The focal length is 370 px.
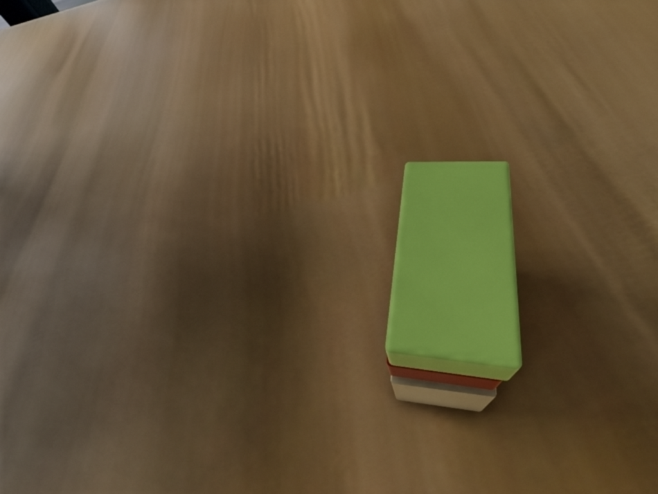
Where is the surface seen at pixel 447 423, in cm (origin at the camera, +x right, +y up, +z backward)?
(4.2, -6.2, -13.2)

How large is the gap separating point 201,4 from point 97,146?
0.585ft

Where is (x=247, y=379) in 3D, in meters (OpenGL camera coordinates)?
(-0.034, -0.055, -0.154)

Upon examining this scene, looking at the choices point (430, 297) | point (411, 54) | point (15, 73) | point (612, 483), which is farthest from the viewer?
point (15, 73)

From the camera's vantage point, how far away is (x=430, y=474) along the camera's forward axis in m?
0.125

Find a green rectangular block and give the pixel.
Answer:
(471,243)

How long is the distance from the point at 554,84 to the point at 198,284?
216mm

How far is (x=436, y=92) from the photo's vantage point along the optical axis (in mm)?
219

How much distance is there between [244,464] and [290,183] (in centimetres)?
13.4

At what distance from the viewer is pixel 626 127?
0.179m

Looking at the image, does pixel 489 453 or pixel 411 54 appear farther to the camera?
pixel 411 54

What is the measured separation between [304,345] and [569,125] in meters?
0.168

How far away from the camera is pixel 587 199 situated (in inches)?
6.47

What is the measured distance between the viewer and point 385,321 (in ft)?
0.508

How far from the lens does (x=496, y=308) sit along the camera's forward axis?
0.088 meters

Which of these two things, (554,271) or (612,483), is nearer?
(612,483)

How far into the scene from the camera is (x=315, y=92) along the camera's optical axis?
9.52 inches

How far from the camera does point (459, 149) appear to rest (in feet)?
0.634
